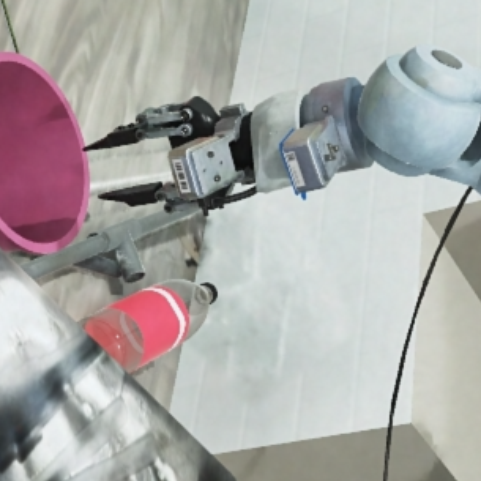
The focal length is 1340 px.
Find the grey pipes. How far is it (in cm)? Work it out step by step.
Location: (93, 246)
Edges: (106, 227), (127, 282)
Size in pixels = √((127 - 106)² + (282 - 227)²) = 59 px
Physical size ≈ 7.4 cm
Depth = focal length · physical size / size in pixels = 1340 · 7.4 / 59 = 168.1 cm
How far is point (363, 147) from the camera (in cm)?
108.5
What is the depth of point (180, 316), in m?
1.698
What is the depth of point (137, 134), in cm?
114.0
